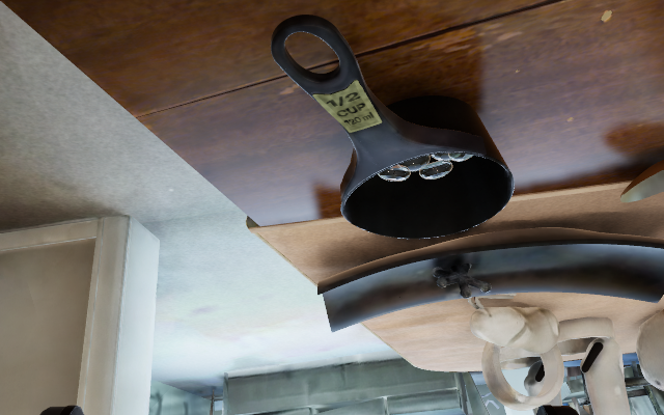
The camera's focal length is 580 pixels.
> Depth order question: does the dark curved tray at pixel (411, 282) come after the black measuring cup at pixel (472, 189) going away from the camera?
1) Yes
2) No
1
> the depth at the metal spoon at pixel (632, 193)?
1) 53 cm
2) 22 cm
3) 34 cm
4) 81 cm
3
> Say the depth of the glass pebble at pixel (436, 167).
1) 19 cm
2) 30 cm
2
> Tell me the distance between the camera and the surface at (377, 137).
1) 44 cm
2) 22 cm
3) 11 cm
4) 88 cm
2
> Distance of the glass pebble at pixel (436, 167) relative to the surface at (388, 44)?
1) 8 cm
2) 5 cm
1
